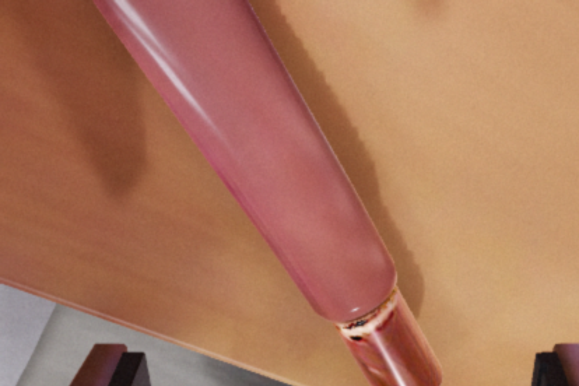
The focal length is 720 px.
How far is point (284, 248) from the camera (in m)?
0.14
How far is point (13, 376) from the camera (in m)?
1.16
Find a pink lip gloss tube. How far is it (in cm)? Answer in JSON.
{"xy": [195, 70], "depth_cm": 12.6}
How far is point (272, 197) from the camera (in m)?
0.13
